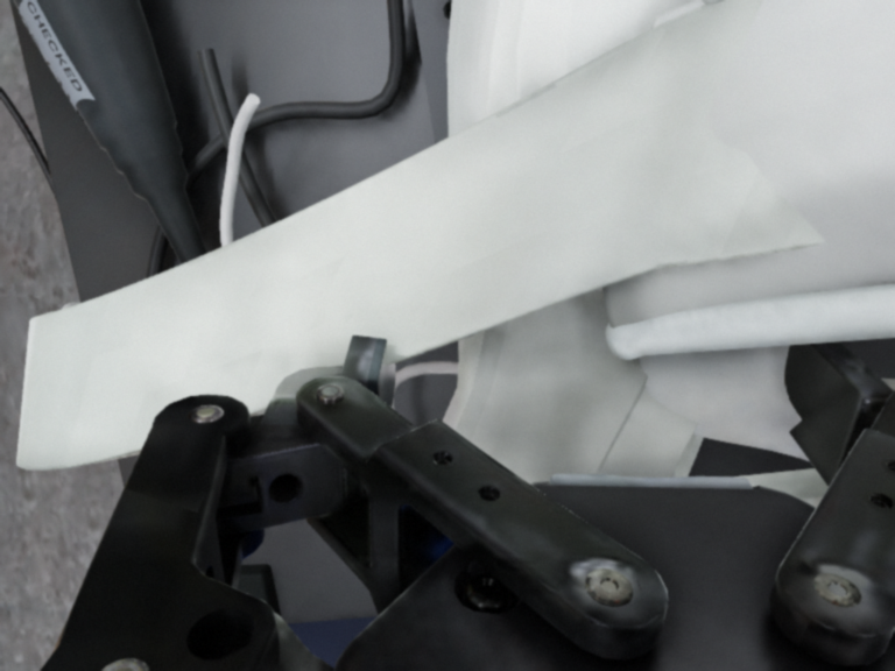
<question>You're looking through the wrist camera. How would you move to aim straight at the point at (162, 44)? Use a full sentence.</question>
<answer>Aligning the claw with the point at (162, 44) in the gripper frame takes 13.7 centimetres left and 5.0 centimetres up.</answer>
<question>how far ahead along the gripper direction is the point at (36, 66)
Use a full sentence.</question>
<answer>Depth-wise, along the approach, the point at (36, 66) lies in front of the fingers by 13.6 centimetres.</answer>
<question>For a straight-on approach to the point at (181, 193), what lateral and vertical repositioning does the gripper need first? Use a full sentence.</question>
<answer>To point right at the point at (181, 193), I need to shift 12.6 centimetres left and 0.4 centimetres up.</answer>
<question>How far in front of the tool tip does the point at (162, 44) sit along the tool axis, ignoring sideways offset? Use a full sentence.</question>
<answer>The axial distance from the jaws to the point at (162, 44) is 12.8 centimetres.</answer>
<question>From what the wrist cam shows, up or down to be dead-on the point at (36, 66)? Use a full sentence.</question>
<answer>To point right at the point at (36, 66), the image-frame shift for the gripper is up.</answer>
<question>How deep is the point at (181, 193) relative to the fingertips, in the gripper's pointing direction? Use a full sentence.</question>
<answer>The along-axis distance from the fingertips to the point at (181, 193) works out to 9.2 centimetres.</answer>
